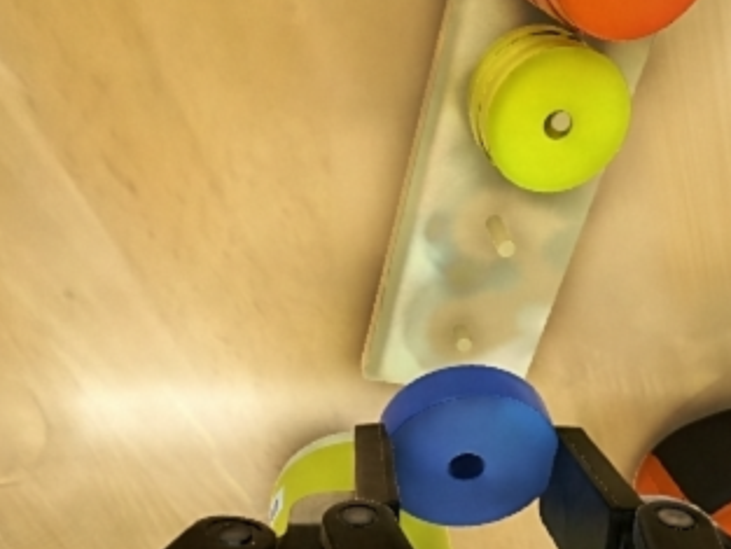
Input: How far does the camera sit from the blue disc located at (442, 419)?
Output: about 5.6 inches
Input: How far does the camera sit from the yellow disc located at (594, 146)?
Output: about 7.9 inches
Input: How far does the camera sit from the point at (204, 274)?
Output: about 10.1 inches
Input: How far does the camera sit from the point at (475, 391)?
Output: about 5.6 inches
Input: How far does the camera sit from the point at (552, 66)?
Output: about 7.5 inches
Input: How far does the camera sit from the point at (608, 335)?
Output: about 10.9 inches
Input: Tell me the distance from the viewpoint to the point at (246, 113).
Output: about 9.2 inches
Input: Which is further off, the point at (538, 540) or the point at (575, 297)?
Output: the point at (538, 540)
